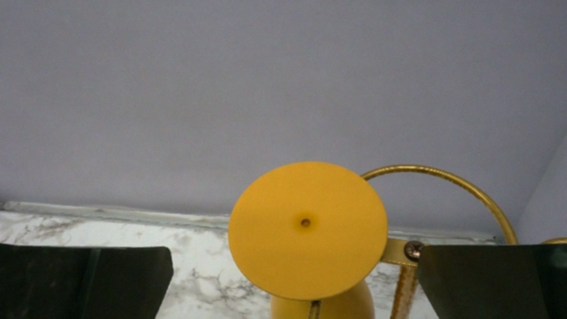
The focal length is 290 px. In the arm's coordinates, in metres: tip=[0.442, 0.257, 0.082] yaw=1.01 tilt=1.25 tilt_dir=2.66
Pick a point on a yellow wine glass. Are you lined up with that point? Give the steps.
Yellow wine glass: at (338, 214)
Going straight down, the gripper lands at: (310, 280)
Offset right in the picture ≈ 0.015 m
Offset up in the picture ≈ 0.032 m
Picture right, in the arm's axes = (cos(yaw), sin(yaw)) = (cos(1.01), sin(1.01)) = (0.532, 0.847)
Picture up, in the arm's axes = (-sin(yaw), cos(yaw)) = (-0.847, 0.532)
Move = offset right × picture right + offset up × picture up = 0.015 × (0.532, 0.847) + 0.032 × (-0.847, 0.532) = (-0.019, 0.030) m
Goal = tip + move = (0.442, 0.257) + (-0.019, 0.030) = (0.423, 0.287) m
Length of the move = √((-0.019)² + 0.030²) = 0.036 m
Lined up (within 0.02 m)? 0.036 ≥ 0.02, so no
